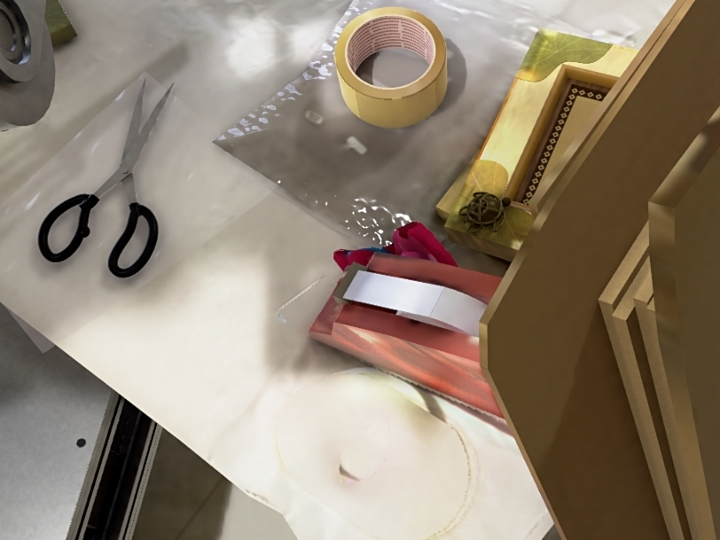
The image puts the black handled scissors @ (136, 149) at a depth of seventy-seven centimetres.
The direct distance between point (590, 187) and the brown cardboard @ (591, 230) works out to three centimetres.
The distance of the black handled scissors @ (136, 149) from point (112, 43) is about fourteen centimetres.
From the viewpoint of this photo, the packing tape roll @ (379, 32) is seventy-six centimetres away.
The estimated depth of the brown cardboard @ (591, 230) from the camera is forty-six centimetres.
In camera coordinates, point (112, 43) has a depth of eighty-four centimetres.
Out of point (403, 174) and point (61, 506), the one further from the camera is point (61, 506).
